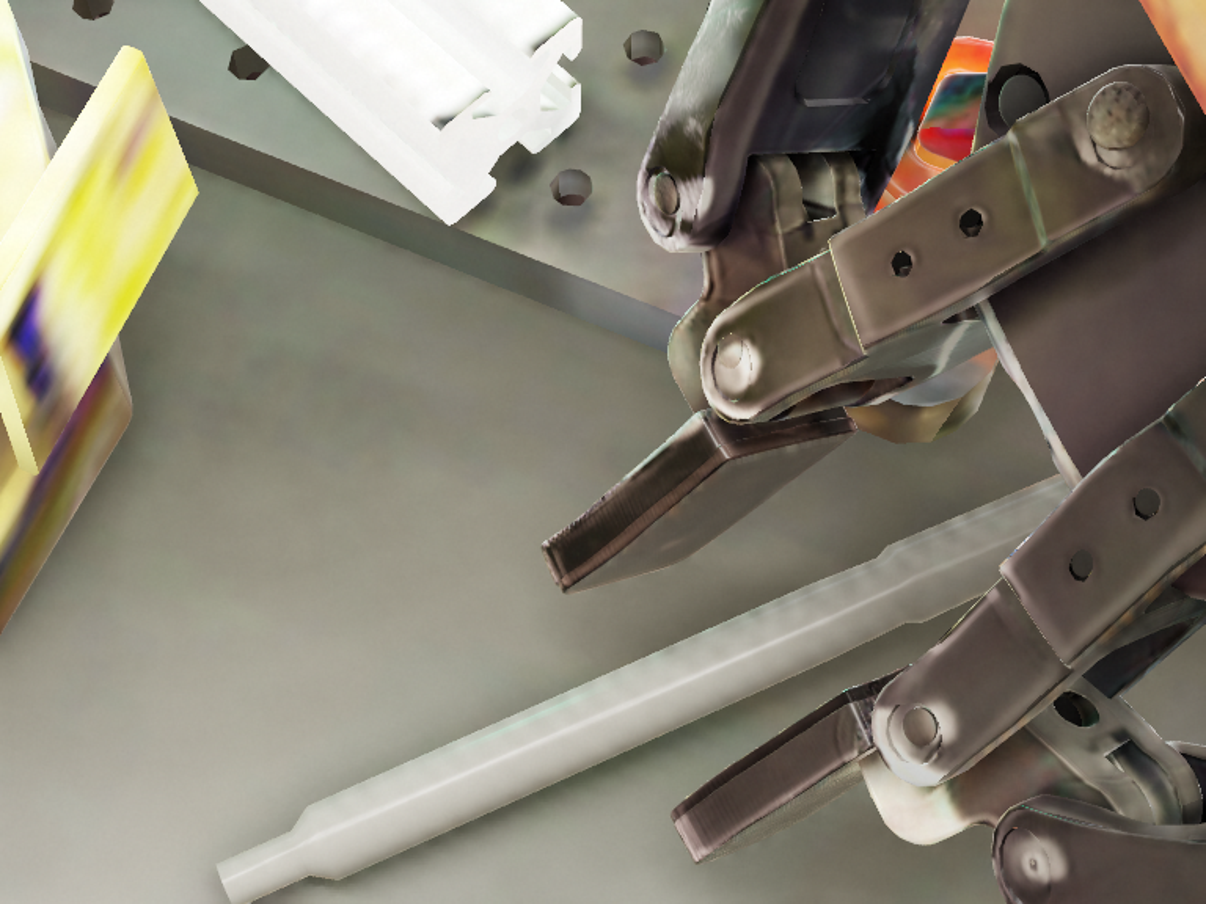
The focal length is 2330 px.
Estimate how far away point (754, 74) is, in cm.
24.6
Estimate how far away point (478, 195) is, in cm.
31.9
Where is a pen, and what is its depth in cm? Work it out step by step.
Position in the image: (529, 757)
Edge pixels: (634, 660), (666, 732)
Size in the image = √((666 - 634)² + (732 - 660)²) = 79 px
True size ≈ 1.0 cm
Depth = focal length × true size / size in the image = 2330 × 1.0 / 79 = 29.5 cm
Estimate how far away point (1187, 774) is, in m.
0.242
